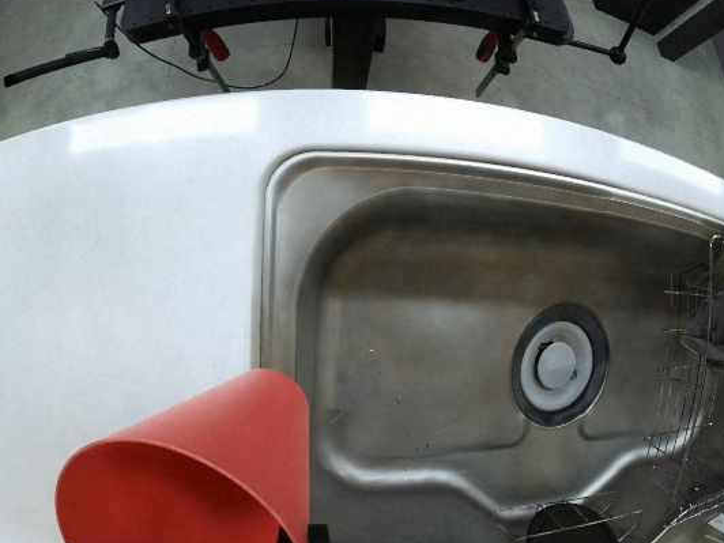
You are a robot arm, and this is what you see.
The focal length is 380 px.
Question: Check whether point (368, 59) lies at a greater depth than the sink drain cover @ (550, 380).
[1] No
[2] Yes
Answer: 2

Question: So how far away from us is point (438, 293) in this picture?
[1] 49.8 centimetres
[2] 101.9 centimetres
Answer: 1

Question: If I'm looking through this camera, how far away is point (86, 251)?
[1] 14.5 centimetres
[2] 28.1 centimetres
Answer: 2

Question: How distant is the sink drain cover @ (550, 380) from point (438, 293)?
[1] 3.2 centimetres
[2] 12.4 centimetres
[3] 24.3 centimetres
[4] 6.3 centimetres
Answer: 3

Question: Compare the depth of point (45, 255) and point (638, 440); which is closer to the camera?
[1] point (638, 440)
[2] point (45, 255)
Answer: 2

